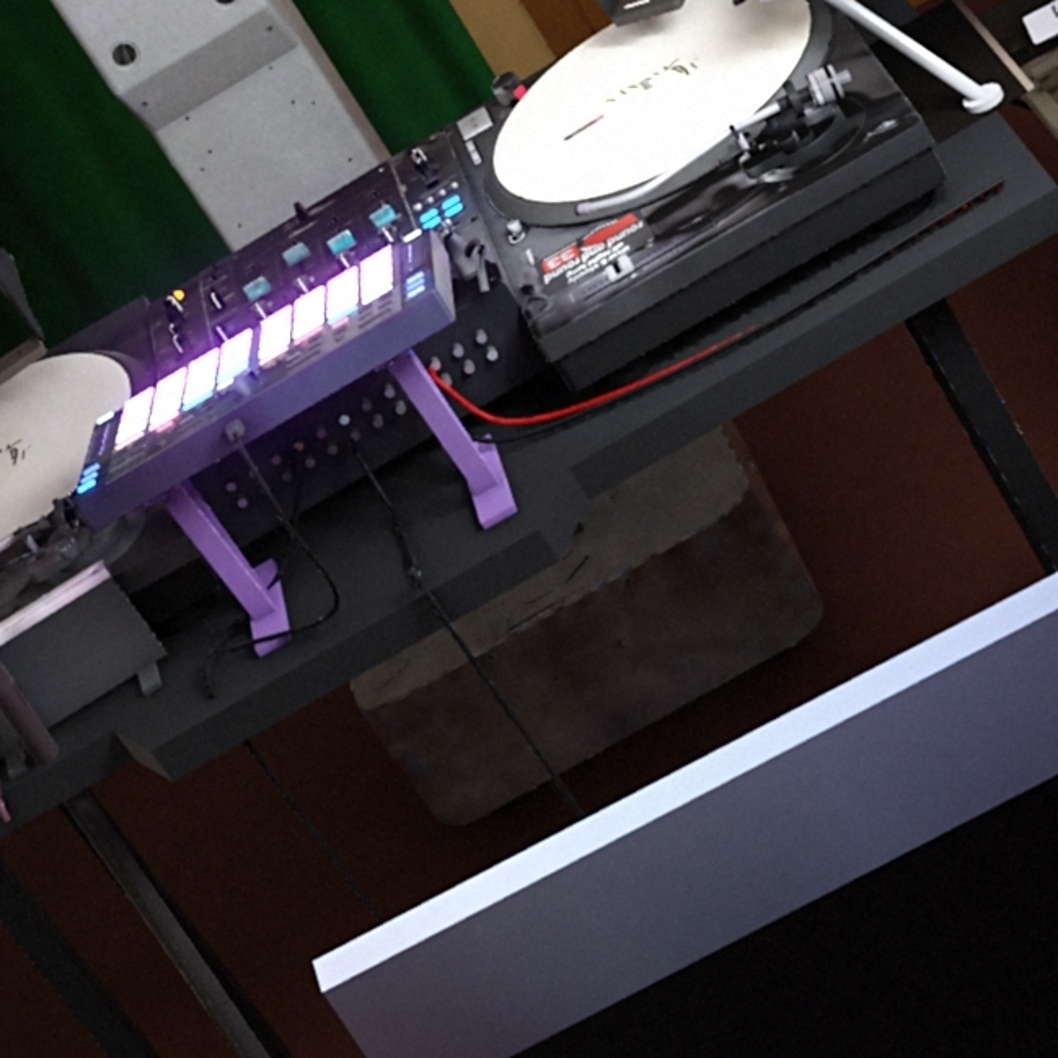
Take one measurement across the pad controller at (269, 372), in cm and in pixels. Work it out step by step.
True span ≈ 33.8 cm
Opposite edges: (78, 486), (449, 267)
Apparent span = √((449 - 78)² + (486 - 267)²) = 431 px
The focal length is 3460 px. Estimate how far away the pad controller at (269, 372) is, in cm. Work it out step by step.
Depth = focal length · true span / apparent span = 3460 · 33.8 / 431 = 271.3 cm
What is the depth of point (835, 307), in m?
2.74
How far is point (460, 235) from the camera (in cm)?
294.7
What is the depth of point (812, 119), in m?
2.78
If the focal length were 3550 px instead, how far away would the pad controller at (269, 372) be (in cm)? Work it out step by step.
Depth = focal length · true span / apparent span = 3550 · 33.8 / 431 = 278.4 cm
